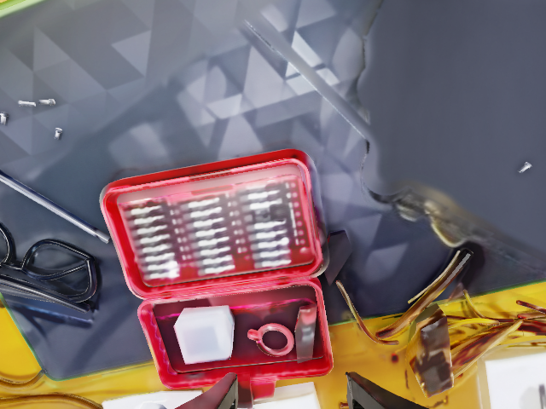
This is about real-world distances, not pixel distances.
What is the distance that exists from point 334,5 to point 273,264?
0.199 m

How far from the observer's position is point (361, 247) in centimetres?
26.9

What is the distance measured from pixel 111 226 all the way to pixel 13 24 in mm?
165

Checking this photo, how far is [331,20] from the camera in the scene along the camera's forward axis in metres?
0.223

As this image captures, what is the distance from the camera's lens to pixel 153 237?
0.875 feet

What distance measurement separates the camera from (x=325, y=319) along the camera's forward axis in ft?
0.878

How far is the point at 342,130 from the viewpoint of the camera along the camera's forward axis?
244 mm

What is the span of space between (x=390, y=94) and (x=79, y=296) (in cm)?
31.1

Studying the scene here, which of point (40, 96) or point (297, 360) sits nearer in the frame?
point (40, 96)

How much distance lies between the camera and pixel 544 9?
214mm

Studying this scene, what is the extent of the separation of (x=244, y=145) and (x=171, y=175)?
0.061 meters

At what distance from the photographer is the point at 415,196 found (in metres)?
0.255

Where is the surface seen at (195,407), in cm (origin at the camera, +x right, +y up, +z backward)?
(-2.7, -7.0, -11.0)

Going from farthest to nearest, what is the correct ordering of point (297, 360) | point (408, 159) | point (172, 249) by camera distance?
1. point (297, 360)
2. point (172, 249)
3. point (408, 159)

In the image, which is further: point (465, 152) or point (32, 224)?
point (32, 224)

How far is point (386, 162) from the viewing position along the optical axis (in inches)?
9.78

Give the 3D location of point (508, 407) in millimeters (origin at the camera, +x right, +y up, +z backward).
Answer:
(215, -186, -290)
